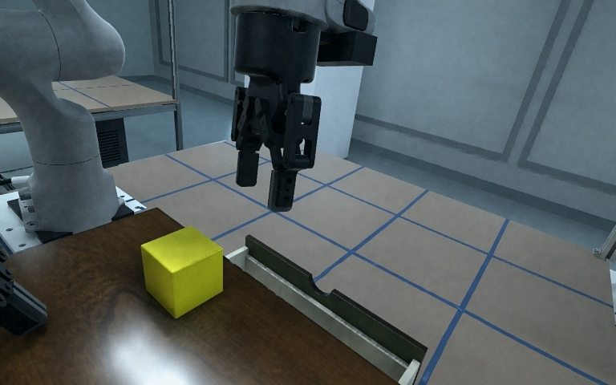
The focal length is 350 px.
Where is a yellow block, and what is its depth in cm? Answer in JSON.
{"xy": [178, 283], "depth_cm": 27.6}
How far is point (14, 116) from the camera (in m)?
1.292
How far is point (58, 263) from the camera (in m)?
0.333
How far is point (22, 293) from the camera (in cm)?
25.2
